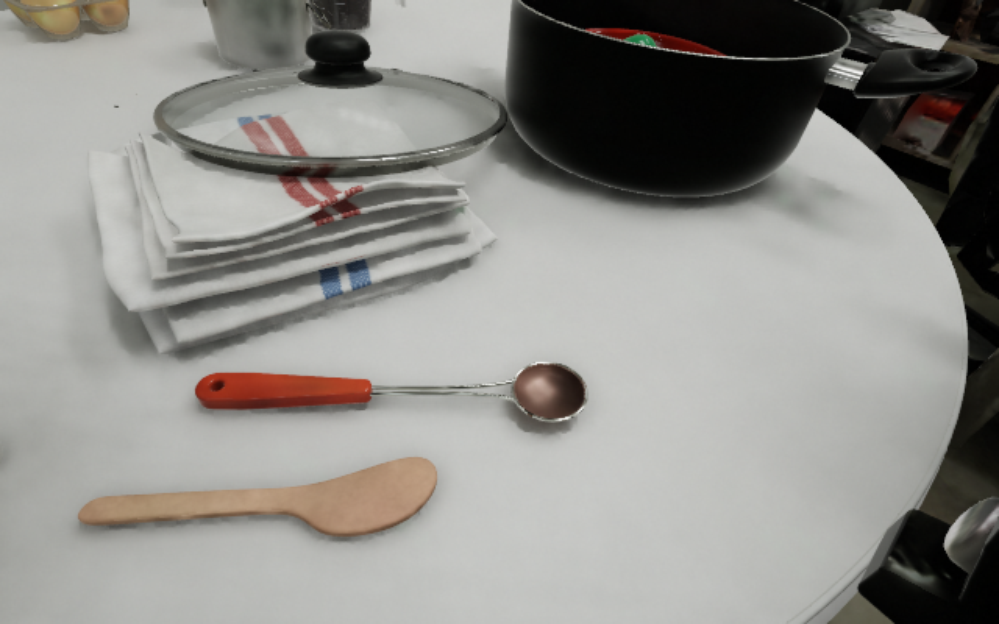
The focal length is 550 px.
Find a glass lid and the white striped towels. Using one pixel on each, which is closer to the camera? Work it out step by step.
Glass lid: at (275, 138), depth ≈ 32.3 cm
White striped towels: at (161, 217), depth ≈ 27.1 cm
Compare the depths: 27.1 < 32.3
Answer: white striped towels
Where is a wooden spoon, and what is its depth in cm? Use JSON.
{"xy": [394, 482], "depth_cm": 21.1}
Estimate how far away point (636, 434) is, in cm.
24.4
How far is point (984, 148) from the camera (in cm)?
118.4
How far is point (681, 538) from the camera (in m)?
0.210
